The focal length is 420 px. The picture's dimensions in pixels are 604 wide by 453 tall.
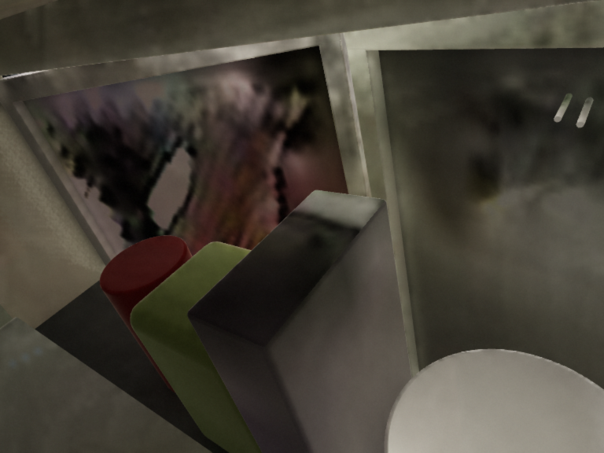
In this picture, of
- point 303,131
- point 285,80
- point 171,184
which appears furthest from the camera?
point 171,184

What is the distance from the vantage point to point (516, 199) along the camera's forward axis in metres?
0.295

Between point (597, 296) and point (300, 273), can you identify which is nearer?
point (300, 273)

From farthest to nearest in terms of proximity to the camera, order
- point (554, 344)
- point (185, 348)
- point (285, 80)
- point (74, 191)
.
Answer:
point (74, 191) > point (285, 80) > point (554, 344) > point (185, 348)

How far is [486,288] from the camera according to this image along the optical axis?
363 mm

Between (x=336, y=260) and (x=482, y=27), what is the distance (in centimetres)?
16.1

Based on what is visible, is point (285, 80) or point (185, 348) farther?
point (285, 80)

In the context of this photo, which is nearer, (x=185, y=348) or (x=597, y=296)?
(x=185, y=348)

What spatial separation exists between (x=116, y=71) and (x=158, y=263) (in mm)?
213

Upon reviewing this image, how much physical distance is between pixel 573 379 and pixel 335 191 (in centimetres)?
28.4

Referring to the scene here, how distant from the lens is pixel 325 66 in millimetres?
368

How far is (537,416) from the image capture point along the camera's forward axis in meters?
0.262

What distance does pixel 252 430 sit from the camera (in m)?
0.239

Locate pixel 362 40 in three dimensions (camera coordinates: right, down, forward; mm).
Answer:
(44, -136, 304)

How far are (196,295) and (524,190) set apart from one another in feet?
0.788

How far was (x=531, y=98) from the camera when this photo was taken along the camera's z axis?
251mm

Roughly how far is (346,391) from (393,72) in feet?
0.752

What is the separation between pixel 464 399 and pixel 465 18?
0.777ft

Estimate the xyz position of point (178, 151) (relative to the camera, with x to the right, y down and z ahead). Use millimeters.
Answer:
(-146, -89, 492)

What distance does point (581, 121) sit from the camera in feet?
0.659

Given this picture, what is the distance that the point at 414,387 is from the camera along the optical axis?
0.819 ft

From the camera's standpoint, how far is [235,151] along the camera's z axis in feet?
1.534

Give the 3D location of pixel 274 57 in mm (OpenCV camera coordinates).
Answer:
(-25, -159, 390)
